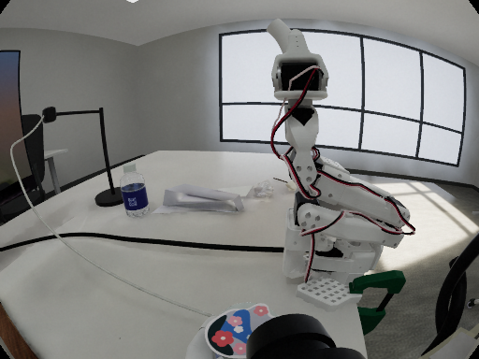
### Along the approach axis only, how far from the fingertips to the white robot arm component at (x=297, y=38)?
around 9cm

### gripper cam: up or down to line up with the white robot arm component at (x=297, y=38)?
up

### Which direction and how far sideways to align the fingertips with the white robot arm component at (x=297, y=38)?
5cm right

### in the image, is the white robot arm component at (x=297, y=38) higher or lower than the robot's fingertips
higher

